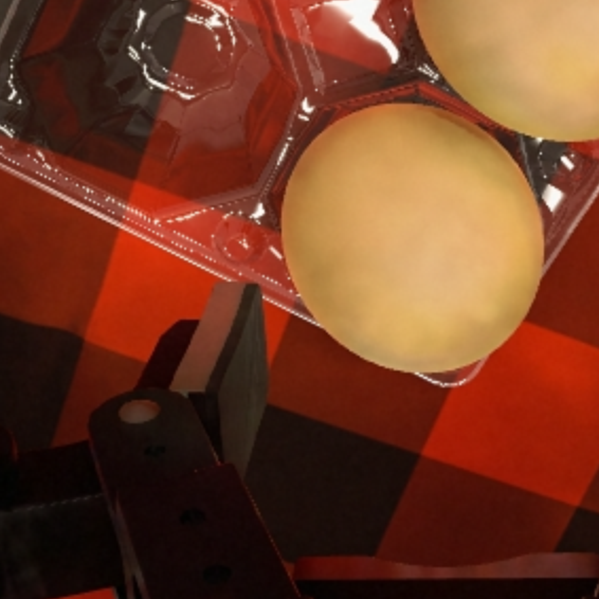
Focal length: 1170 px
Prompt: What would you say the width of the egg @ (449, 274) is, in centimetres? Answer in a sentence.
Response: The egg @ (449, 274) measures 4.4 cm across.

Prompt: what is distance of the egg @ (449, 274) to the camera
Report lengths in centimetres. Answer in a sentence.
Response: The camera is separated from the egg @ (449, 274) by 18.0 cm.

